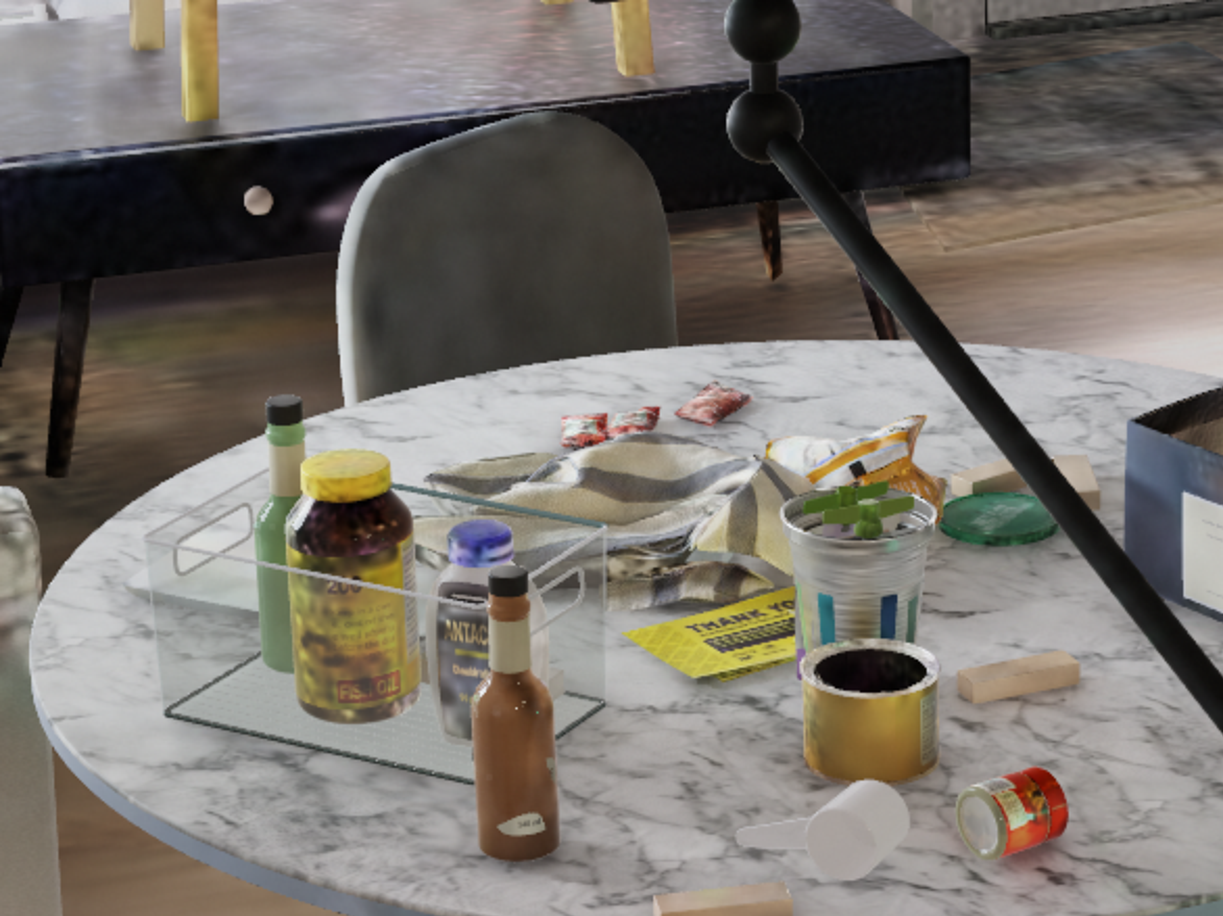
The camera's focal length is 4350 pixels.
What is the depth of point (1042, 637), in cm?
285.5
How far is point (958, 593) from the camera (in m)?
2.927
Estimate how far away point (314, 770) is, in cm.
267.6
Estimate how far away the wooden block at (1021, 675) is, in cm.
284.2
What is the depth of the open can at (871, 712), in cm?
266.2
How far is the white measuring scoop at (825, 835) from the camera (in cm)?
258.6
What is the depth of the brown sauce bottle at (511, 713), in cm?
265.9
